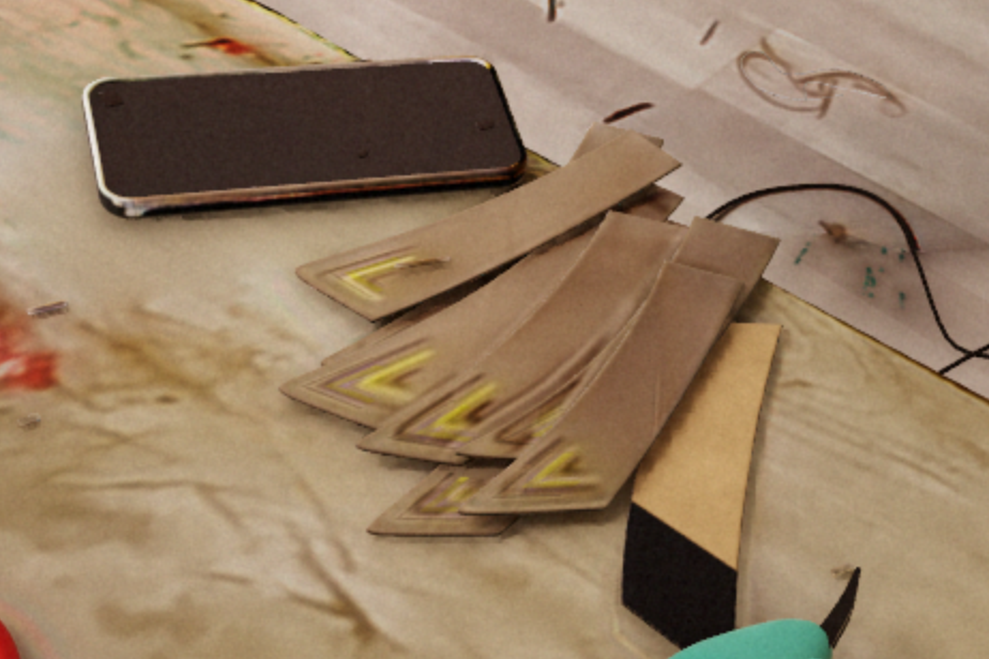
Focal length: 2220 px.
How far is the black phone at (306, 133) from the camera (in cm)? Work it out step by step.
Real span ≈ 16.3 cm
Edge pixels: (89, 150), (513, 118)
Span in pixels = √((513 − 89)² + (150 − 118)²) = 425 px
Distance = focal length × real span ÷ span in pixels = 2220 × 16.3 ÷ 425 = 85.1 cm
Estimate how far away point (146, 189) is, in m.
0.823
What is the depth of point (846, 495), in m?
0.764
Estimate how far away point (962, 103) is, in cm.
180.3
